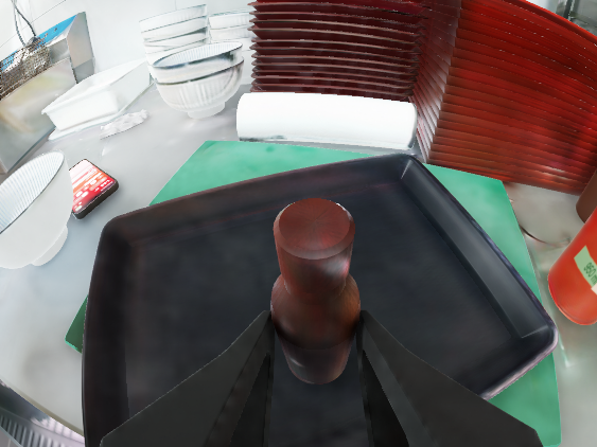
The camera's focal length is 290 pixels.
Input: Check: the tray near (573, 28) lies to the left of the end effector? (yes/no)
Output: No.
Input: What move in the plane perpendicular to the gripper's axis makes the tool tip face the ribbed bowl near (25, 237) head-on in inches? A rough figure will do. Answer in a sentence.
Output: The offset is 11 in left and 0 in up.
Input: How far past the fingertips, in the pointing direction, is the ribbed bowl near (25, 237) in inches? A rough figure will do. Tell me briefly.
Output: 3 in along the approach axis.
Input: Measured only along the gripper's pointing direction, how far away from the fingertips is the tray near (573, 28) in inches? A rough figure will do. Tell me briefly.
Output: Close to 6 in.
